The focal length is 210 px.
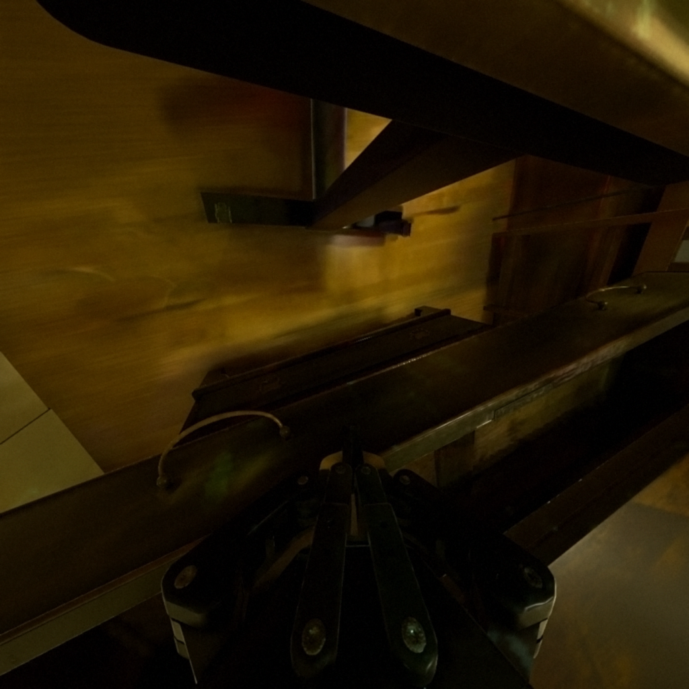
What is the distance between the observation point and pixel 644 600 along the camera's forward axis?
0.706ft

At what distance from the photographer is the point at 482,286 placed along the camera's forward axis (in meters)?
1.155

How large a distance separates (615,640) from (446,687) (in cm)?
33.9

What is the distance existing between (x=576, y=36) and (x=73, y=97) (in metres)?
0.979

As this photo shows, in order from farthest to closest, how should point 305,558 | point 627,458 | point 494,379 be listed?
point 627,458, point 494,379, point 305,558

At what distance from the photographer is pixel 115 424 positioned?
777mm

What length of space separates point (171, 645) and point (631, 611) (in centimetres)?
50.0

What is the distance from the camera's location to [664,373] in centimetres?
39.4

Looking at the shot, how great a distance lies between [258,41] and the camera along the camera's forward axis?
0.097 meters

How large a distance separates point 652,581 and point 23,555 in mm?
543

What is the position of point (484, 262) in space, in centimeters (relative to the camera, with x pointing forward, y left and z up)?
(110.6, -72.7, 42.4)

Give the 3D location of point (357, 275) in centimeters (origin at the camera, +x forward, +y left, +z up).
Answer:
(89.9, -5.5, 29.0)

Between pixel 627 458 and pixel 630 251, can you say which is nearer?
pixel 627 458

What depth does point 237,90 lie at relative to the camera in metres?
0.601

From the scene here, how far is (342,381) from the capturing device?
0.604 meters

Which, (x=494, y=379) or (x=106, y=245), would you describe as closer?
(x=494, y=379)

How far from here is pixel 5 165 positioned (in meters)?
0.512
